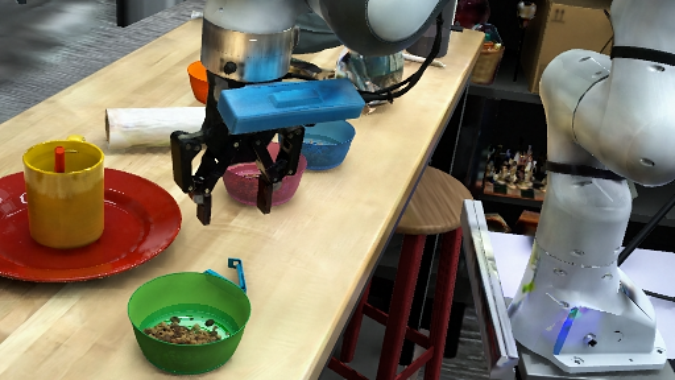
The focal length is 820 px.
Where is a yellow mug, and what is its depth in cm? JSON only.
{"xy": [57, 195], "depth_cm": 89.9}
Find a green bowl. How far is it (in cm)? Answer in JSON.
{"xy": [144, 312], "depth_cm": 83.2}
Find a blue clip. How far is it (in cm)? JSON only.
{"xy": [237, 268], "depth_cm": 93.7}
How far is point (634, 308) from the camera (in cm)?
110.0
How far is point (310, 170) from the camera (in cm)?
120.0
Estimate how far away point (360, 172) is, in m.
1.215
